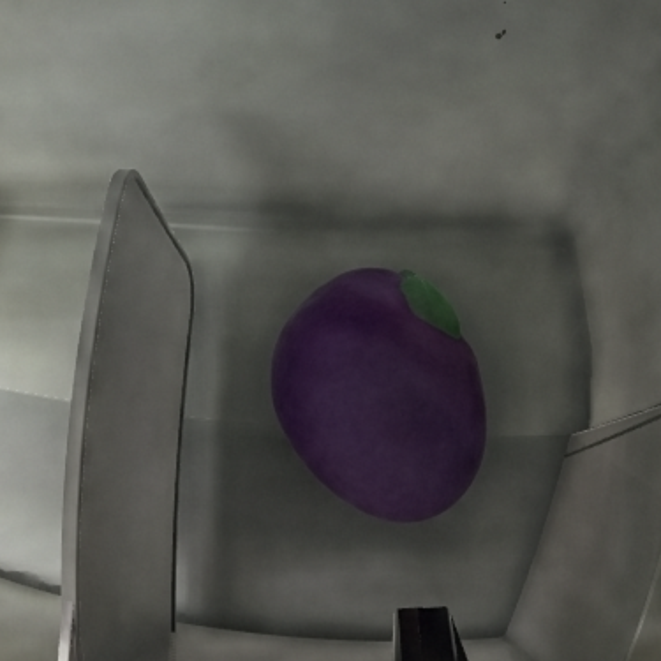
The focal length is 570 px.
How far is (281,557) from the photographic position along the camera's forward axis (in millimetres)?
195

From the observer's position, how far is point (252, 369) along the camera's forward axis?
0.211 metres

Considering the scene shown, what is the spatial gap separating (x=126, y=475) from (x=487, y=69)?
0.483 feet

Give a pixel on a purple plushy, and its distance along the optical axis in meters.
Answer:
(393, 342), 0.149 meters

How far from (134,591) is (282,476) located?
0.073m

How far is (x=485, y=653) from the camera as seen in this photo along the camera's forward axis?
0.549 feet

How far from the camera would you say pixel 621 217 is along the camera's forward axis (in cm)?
17.3

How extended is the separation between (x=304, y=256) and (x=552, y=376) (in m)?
0.109

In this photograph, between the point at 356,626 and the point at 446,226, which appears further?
the point at 446,226

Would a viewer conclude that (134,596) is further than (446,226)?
No

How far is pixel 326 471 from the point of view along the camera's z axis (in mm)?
155

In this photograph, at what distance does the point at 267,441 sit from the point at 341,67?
0.131 m

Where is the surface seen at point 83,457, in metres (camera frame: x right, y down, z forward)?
(-0.054, 0.029, 0.115)

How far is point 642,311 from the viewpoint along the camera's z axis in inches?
6.43

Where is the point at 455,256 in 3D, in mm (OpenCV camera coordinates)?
(50, -29, 221)

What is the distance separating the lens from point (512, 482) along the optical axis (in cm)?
19.9

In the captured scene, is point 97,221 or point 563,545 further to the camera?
point 97,221

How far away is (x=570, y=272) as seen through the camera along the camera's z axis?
0.711 feet
